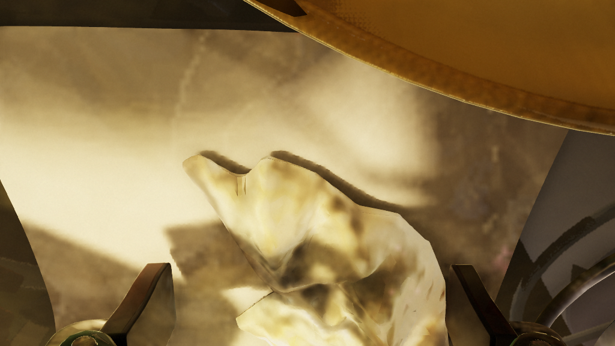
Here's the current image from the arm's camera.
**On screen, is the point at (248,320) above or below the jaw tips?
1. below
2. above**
1. below

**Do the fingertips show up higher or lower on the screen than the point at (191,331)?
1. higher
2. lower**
1. higher

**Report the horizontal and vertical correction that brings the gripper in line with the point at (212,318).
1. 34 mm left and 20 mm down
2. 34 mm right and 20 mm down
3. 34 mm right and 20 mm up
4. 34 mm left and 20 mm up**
1. 34 mm left and 20 mm down

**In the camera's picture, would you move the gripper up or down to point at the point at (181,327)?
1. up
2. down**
2. down

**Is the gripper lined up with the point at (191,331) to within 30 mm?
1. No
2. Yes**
1. No

